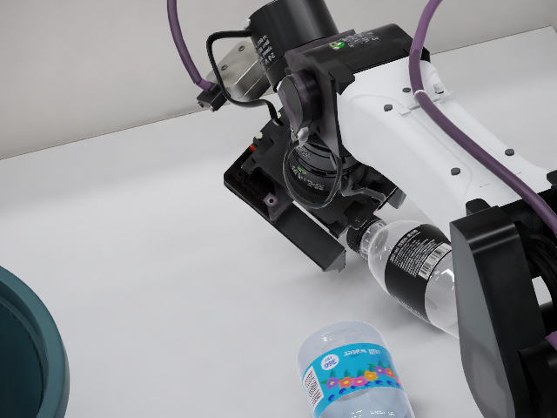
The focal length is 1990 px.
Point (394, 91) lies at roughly 1.20 m from the camera.
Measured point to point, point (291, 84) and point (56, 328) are 0.23 m apart.
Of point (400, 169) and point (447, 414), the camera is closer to point (400, 169).
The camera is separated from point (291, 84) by 1.25 m.
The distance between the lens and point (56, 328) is 1.14 m.
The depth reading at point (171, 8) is 1.42 m.
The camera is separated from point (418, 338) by 1.46 m.
